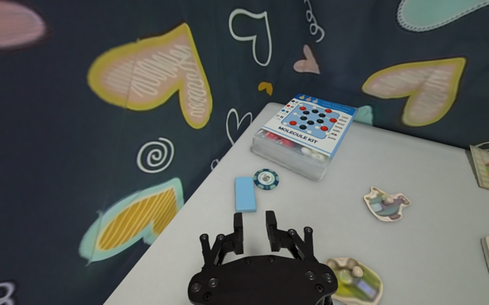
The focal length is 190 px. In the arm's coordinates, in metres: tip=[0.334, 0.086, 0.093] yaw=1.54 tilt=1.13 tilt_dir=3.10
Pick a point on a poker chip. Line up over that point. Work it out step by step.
Poker chip: pixel (262, 177)
Going straight down, the gripper lands at: (253, 245)
Error right in the picture ≈ 0.024 m
Error up in the picture ≈ 0.100 m
Picture right, in the arm's axes = (cos(yaw), sin(yaw)) = (cos(1.54), sin(1.54)) = (0.031, 1.000)
Picture up, in the arm's axes = (-sin(yaw), cos(yaw)) = (-1.000, 0.031)
Move = error right * picture right + error up * picture up = 0.024 * (0.031, 1.000) + 0.100 * (-1.000, 0.031) = (-0.099, 0.027) m
Goal = tip + move = (0.334, 0.086) + (-0.099, 0.027) = (0.235, 0.113) m
Length of the move = sqrt((-0.099)^2 + 0.027^2) = 0.103 m
Already lined up (within 0.02 m)? 0.103 >= 0.02, so no
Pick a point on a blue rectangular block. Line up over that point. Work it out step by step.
Blue rectangular block: pixel (245, 187)
Going straight down, the gripper lands at: (253, 245)
Error right in the picture ≈ -0.005 m
Error up in the picture ≈ 0.082 m
Picture right, in the arm's axes = (cos(yaw), sin(yaw)) = (cos(1.54), sin(1.54)) = (0.031, 1.000)
Picture up, in the arm's axes = (-sin(yaw), cos(yaw)) = (-1.000, 0.031)
Move = error right * picture right + error up * picture up = -0.005 * (0.031, 1.000) + 0.082 * (-1.000, 0.031) = (-0.082, -0.002) m
Goal = tip + move = (0.334, 0.086) + (-0.082, -0.002) = (0.252, 0.084) m
Length of the move = sqrt((-0.082)^2 + (-0.002)^2) = 0.082 m
Already lined up (within 0.02 m)? 0.082 >= 0.02, so no
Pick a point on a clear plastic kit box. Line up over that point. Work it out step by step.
Clear plastic kit box: pixel (268, 152)
Going straight down, the gripper lands at: (253, 245)
Error right in the picture ≈ 0.039 m
Error up in the picture ≈ 0.143 m
Picture right, in the arm's axes = (cos(yaw), sin(yaw)) = (cos(1.54), sin(1.54)) = (0.031, 1.000)
Picture up, in the arm's axes = (-sin(yaw), cos(yaw)) = (-1.000, 0.031)
Move = error right * picture right + error up * picture up = 0.039 * (0.031, 1.000) + 0.143 * (-1.000, 0.031) = (-0.142, 0.043) m
Goal = tip + move = (0.334, 0.086) + (-0.142, 0.043) = (0.192, 0.129) m
Length of the move = sqrt((-0.142)^2 + 0.043^2) = 0.148 m
Already lined up (within 0.02 m)? 0.148 >= 0.02, so no
